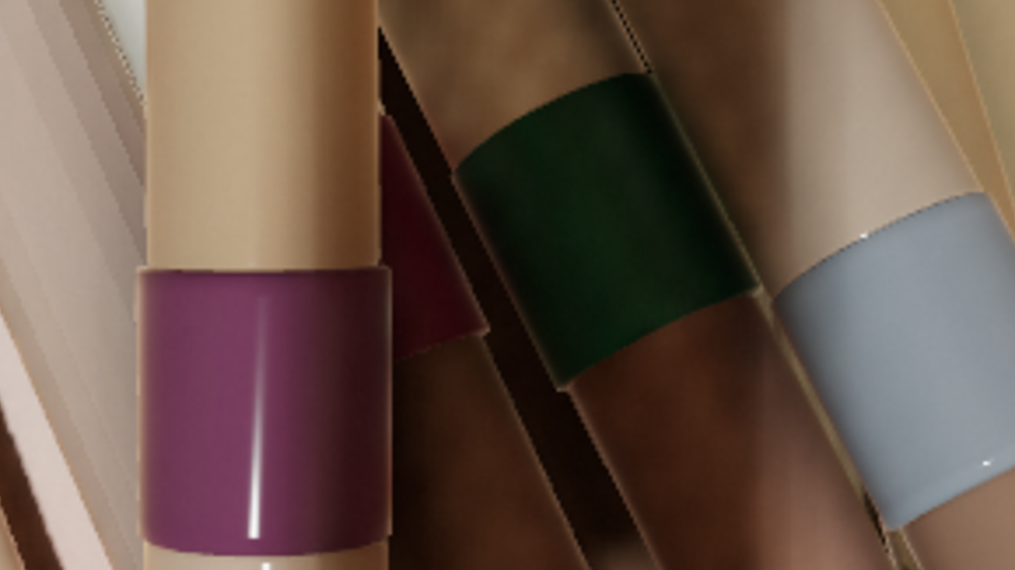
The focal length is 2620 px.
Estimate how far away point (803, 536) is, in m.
0.118
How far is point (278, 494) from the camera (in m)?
0.107
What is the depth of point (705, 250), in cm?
12.1
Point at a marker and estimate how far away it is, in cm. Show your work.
Position in the image: (278, 540)
Endpoints: (136, 391), (392, 391)
Apparent size = 392 − 136 = 256 px
Real size ≈ 1.1 cm
Distance = focal length × real size ÷ apparent size = 2620 × 1.1 ÷ 256 = 11.3 cm
